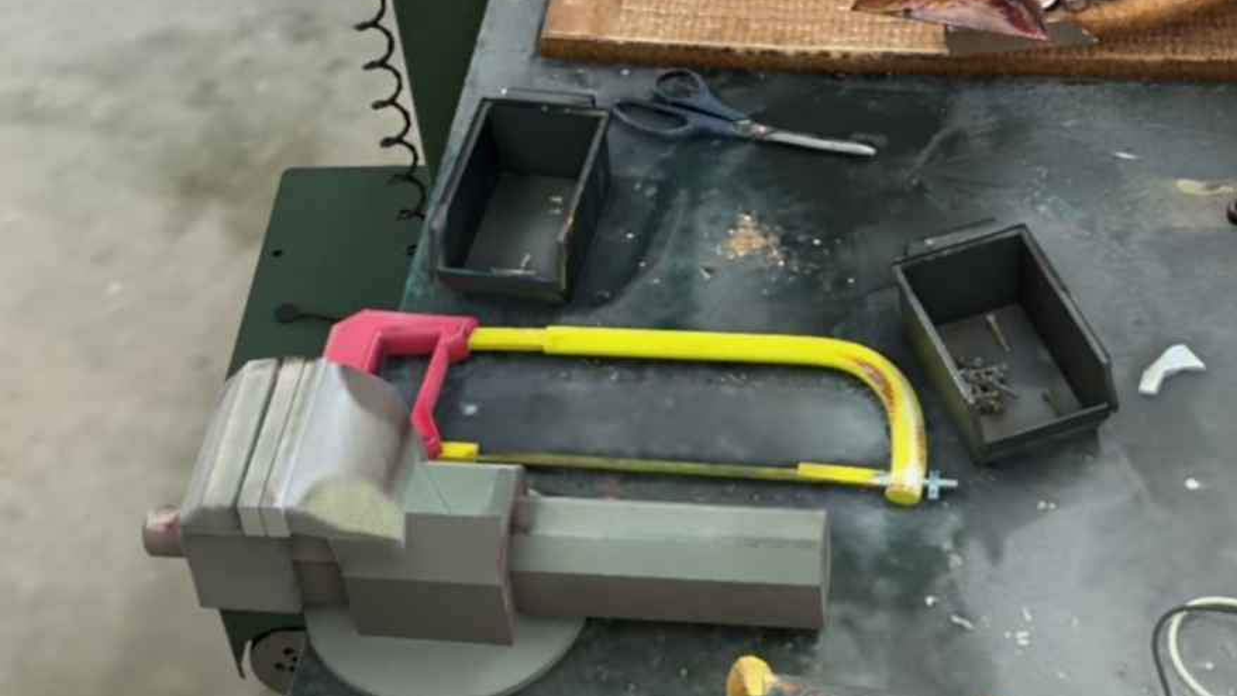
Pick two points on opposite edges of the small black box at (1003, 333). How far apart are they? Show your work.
Actual size ~ 11.8 cm
Endpoints: (925, 377), (1072, 295)
Size in pixels = sqrt((1072 - 925)**2 + (377 - 295)**2) = 168 px
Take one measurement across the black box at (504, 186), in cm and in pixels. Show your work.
Actual size ~ 12.1 cm
Endpoints: (450, 168), (600, 220)
Size in pixels = sqrt((600 - 450)**2 + (220 - 168)**2) = 159 px
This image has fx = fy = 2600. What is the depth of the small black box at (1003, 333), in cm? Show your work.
Distance from the camera = focal length * actual size / size in pixels = 2600 * 11.8 / 168 = 182.6 cm
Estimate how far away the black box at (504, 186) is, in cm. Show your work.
Distance from the camera = focal length * actual size / size in pixels = 2600 * 12.1 / 159 = 197.9 cm
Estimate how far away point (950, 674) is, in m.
1.628
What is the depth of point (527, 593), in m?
1.649
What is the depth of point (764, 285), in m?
1.906
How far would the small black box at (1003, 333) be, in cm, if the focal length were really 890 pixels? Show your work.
Distance from the camera = focal length * actual size / size in pixels = 890 * 11.8 / 168 = 62.5 cm
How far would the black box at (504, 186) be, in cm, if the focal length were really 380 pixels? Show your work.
Distance from the camera = focal length * actual size / size in pixels = 380 * 12.1 / 159 = 28.9 cm
